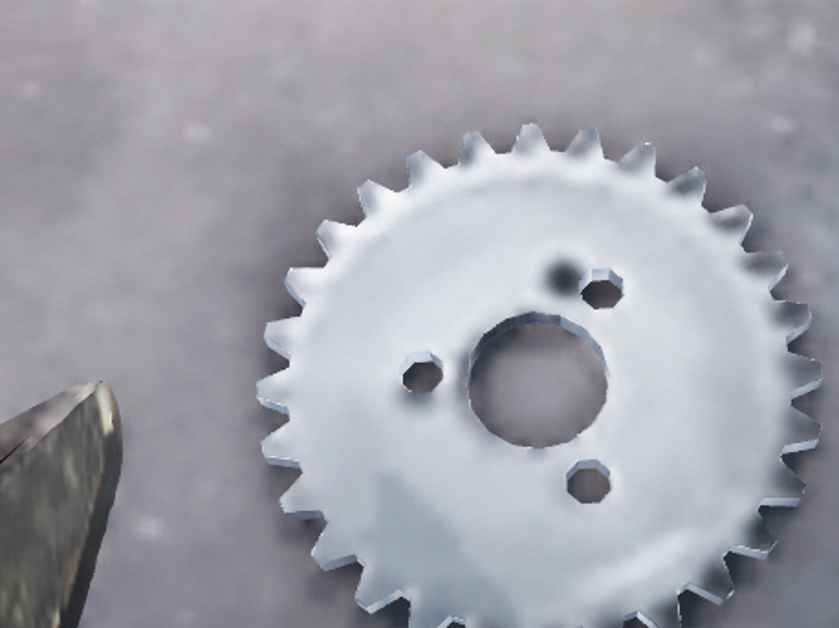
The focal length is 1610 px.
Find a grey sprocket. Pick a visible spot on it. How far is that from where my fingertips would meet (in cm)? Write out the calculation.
Where the fingertips would meet: at (585, 361), depth ≈ 13.5 cm
Grey sprocket: at (682, 400), depth ≈ 17.7 cm
Forward = object depth − fingertip depth = 17.7 − 13.5 = 4.2 cm
Right of the fingertips ≈ 1.4 cm
Down from the fingertips ≈ 0.4 cm
Straight-line distance = √(forward² + right² + down²) = √(4.2² + 1.4² + 0.4²) = 4.4 cm
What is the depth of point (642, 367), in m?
0.179
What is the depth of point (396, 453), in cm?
17.7
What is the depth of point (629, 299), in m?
0.181
